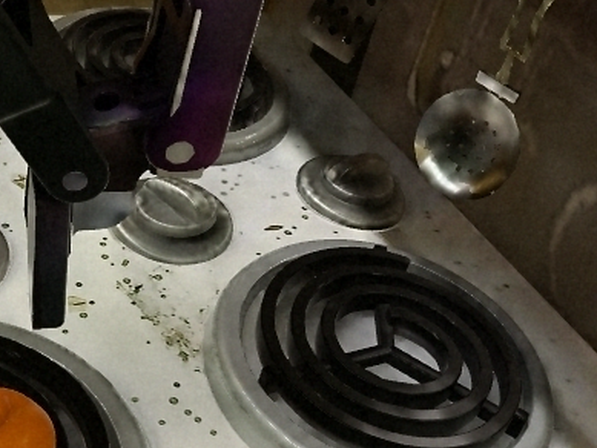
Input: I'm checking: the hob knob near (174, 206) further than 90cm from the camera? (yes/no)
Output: No.
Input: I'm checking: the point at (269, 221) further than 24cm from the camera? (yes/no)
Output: Yes.
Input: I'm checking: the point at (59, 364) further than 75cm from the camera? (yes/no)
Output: No.
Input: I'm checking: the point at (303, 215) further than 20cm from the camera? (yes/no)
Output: Yes.
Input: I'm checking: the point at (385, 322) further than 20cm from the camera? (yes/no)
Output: Yes.
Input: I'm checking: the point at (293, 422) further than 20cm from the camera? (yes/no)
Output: Yes.
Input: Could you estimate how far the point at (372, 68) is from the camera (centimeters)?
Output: About 51.7cm.
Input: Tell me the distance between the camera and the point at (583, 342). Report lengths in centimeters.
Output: About 41.7cm.
